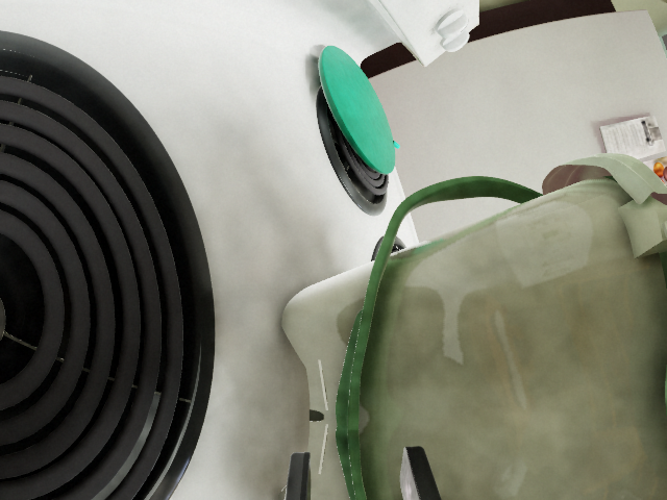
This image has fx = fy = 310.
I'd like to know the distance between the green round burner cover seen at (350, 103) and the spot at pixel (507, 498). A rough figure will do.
~39 centimeters
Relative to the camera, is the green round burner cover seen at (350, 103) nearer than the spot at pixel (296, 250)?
no
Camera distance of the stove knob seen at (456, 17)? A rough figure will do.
~31 centimeters
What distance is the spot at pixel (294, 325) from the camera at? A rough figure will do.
~20 centimeters
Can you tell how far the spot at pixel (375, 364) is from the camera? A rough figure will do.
~16 centimeters
